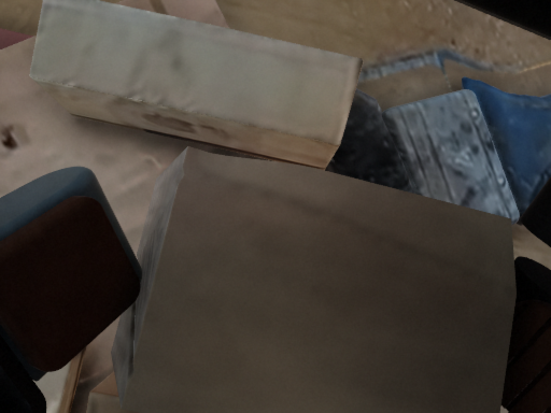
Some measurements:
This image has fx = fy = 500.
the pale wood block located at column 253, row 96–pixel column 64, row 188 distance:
7cm.
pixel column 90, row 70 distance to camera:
13cm.
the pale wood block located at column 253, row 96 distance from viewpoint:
13cm.
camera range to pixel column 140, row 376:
7cm.
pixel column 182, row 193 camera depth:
7cm.
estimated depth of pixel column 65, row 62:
13cm.
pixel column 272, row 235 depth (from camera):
7cm.
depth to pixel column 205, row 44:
14cm.
